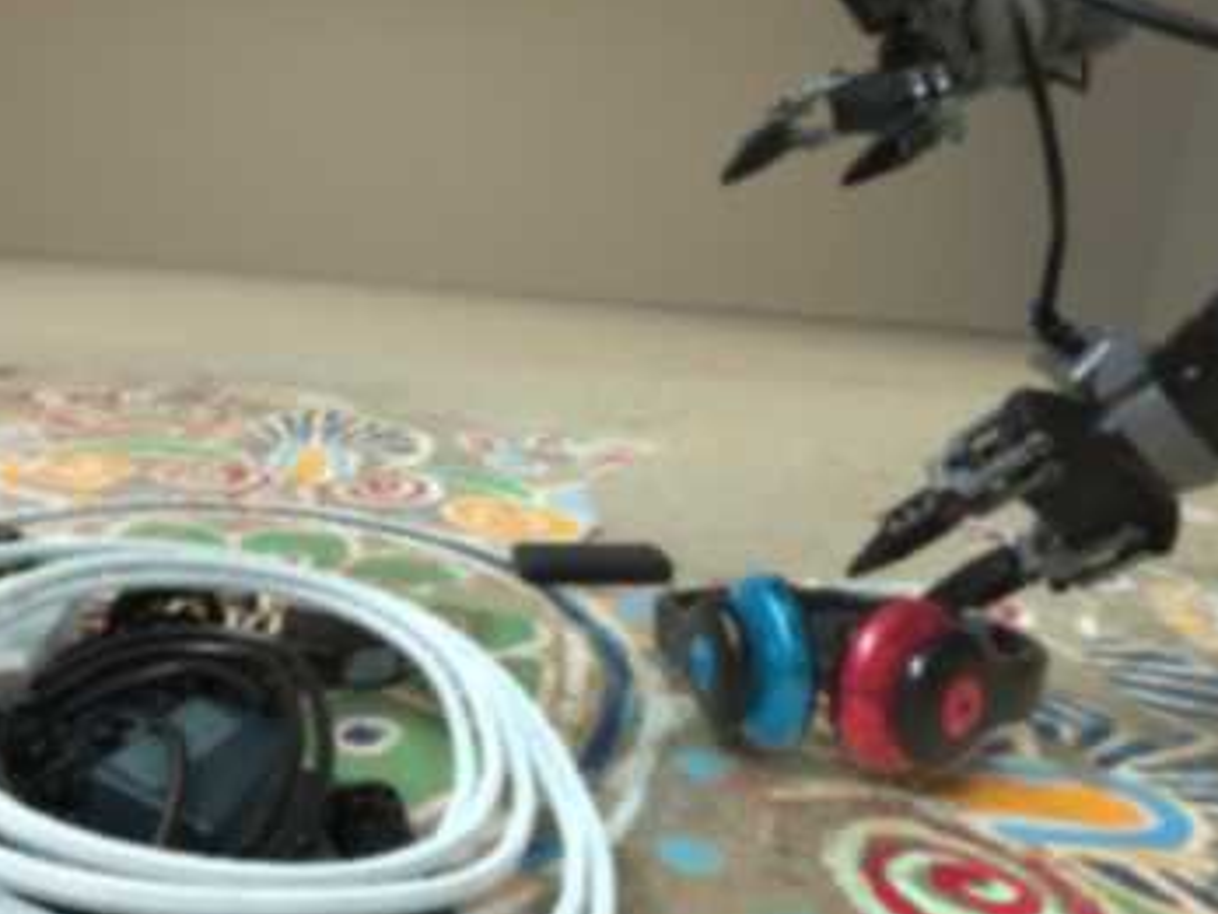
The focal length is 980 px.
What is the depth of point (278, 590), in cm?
39.2
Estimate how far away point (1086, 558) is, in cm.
42.1
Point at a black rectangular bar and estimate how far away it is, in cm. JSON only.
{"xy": [575, 562], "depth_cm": 59.8}
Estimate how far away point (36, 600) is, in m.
0.326
